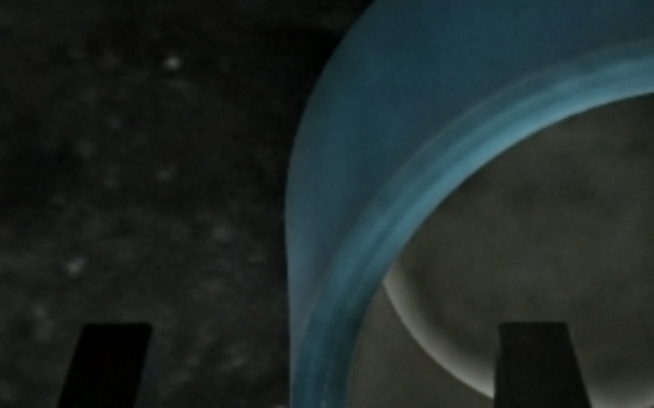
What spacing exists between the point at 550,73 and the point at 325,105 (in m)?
0.062

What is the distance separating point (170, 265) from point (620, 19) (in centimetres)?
10.4

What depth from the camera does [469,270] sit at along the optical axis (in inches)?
10.11

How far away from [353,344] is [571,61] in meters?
0.035

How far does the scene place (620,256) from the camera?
10.08 inches

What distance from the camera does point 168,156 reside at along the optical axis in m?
0.257

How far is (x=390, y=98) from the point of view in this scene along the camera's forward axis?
0.194m

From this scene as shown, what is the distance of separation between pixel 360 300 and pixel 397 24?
0.055m

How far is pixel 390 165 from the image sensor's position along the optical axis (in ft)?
0.571

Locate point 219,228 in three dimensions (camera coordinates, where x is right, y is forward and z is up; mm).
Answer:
(-16, 260, -4)

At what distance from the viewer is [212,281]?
10.34 inches

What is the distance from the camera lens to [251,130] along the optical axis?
0.256m

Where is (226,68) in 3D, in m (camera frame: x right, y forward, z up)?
(-0.014, 0.253, 0.019)

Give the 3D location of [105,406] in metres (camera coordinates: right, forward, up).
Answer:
(-0.020, 0.157, -0.018)

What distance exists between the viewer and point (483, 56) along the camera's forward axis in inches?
7.16

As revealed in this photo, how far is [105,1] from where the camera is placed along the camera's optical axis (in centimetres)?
25.0
